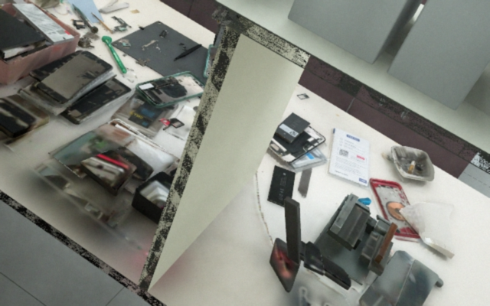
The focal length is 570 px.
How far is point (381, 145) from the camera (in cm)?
128.5
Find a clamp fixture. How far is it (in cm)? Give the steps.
Location: (350, 222)
Opposite edges: (330, 218), (388, 257)
Span in pixels = sqrt((388 - 330)^2 + (257 - 218)^2) = 70 px
Physical span: about 11.6 cm
Depth = focal length * physical span / span in pixels = 570 * 11.6 / 70 = 94.5 cm
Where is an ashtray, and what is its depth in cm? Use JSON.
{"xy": [400, 156], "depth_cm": 126.1}
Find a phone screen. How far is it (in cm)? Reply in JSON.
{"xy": [85, 63], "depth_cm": 110.9}
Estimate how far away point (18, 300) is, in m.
1.52
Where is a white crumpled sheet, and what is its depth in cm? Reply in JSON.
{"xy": [433, 229], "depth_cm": 106.8}
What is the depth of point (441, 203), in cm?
116.9
